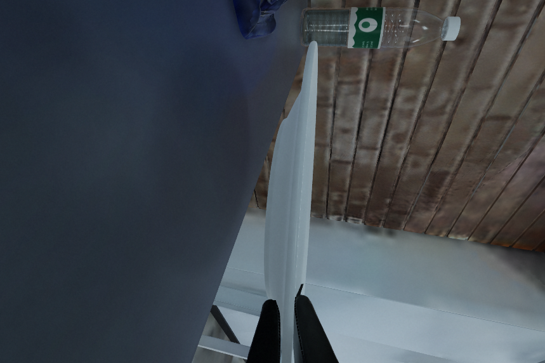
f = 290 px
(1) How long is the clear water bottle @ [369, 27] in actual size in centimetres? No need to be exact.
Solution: It's 22 cm long.
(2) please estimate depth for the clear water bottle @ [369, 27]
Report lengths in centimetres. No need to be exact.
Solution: The camera is 45 cm from the clear water bottle @ [369, 27].
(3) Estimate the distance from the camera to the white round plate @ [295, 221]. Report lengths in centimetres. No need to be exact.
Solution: Maybe 7 cm.
